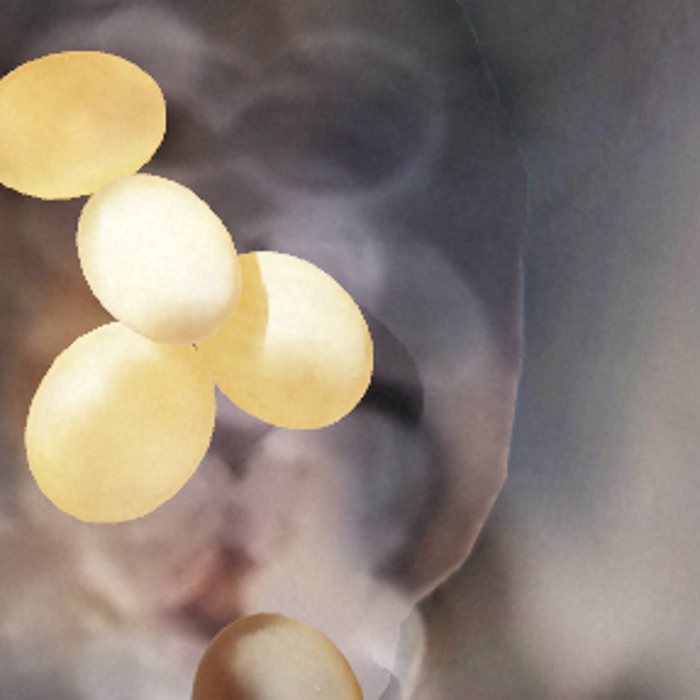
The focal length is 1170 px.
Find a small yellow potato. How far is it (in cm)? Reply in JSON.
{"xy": [115, 398], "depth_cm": 29.9}
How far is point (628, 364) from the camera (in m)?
0.28
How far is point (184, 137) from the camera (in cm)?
33.3
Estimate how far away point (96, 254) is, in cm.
30.2
